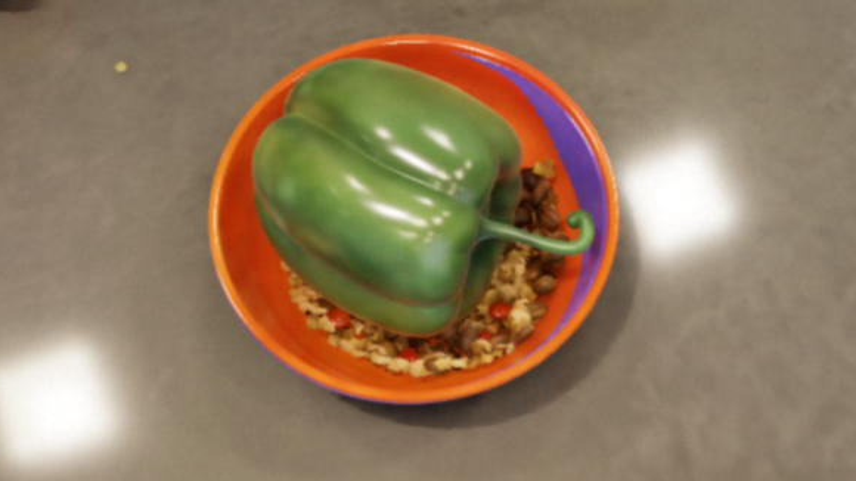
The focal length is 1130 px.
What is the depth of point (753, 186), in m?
0.45
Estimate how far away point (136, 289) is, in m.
0.42
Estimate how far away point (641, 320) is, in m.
0.43
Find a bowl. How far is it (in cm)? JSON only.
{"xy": [583, 164], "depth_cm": 40.7}
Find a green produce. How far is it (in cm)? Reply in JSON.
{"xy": [371, 207], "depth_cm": 33.9}
